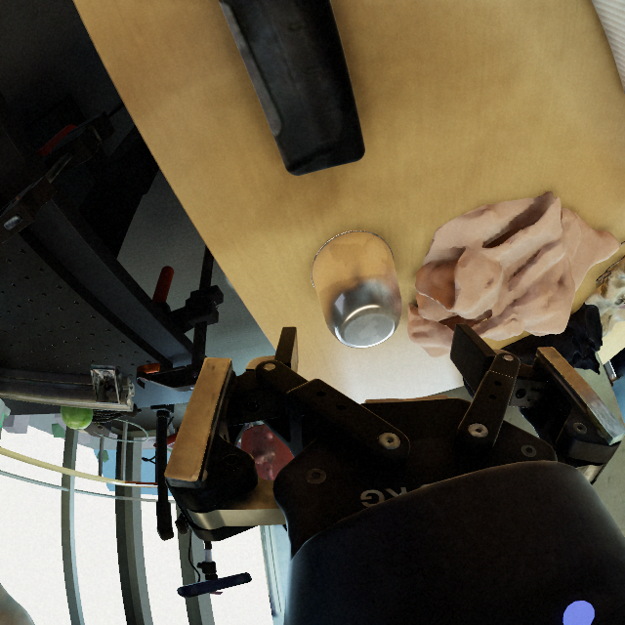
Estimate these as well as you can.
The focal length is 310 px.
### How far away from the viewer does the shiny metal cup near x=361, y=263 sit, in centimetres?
roughly 21.7 cm

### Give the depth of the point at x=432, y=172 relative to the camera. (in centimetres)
roughly 19.0 cm

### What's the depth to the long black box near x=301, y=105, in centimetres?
roughly 12.0 cm

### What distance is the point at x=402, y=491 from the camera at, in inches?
roughly 2.5 in

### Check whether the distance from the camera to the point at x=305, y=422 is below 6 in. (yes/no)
yes

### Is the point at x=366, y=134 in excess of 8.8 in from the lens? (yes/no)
no

